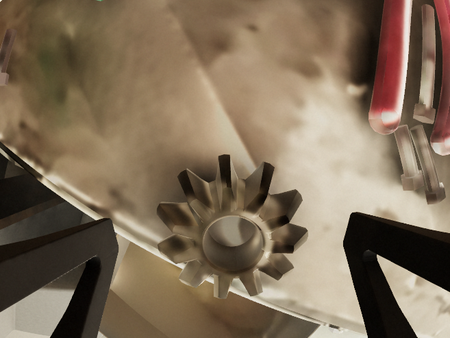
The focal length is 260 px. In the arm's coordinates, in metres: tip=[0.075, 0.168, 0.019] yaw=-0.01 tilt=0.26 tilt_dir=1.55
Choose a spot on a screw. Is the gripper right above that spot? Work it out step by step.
Screw: at (427, 159)
Spot straight below the gripper: (229, 215)
Offset right in the image ≈ 0.097 m
Offset up in the image ≈ 0.025 m
Image right, in the arm's axes = (cos(yaw), sin(yaw)) = (cos(-0.01), sin(-0.01)) = (1.000, -0.010)
Image up, in the arm's axes = (-sin(yaw), cos(yaw)) = (0.010, 1.000)
Move = offset right * image right + offset up * image up = 0.097 * (1.000, -0.010) + 0.025 * (0.010, 1.000) = (0.097, 0.024) m
Goal = tip + move = (0.075, 0.168) + (0.097, 0.024) = (0.172, 0.192) m
Length of the move = sqrt(0.097^2 + 0.024^2) = 0.100 m
Lined up (within 0.02 m)? 0.100 >= 0.02, so no
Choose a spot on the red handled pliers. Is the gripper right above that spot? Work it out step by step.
Red handled pliers: at (394, 52)
Spot straight below the gripper: (229, 215)
Offset right in the image ≈ 0.072 m
Offset up in the image ≈ 0.072 m
Image right, in the arm's axes = (cos(yaw), sin(yaw)) = (cos(-0.01), sin(-0.01)) = (1.000, -0.010)
Image up, in the arm's axes = (-sin(yaw), cos(yaw)) = (0.010, 1.000)
Move = offset right * image right + offset up * image up = 0.072 * (1.000, -0.010) + 0.072 * (0.010, 1.000) = (0.073, 0.071) m
Goal = tip + move = (0.075, 0.168) + (0.073, 0.071) = (0.148, 0.239) m
Length of the move = sqrt(0.073^2 + 0.071^2) = 0.102 m
Lined up (within 0.02 m)? 0.102 >= 0.02, so no
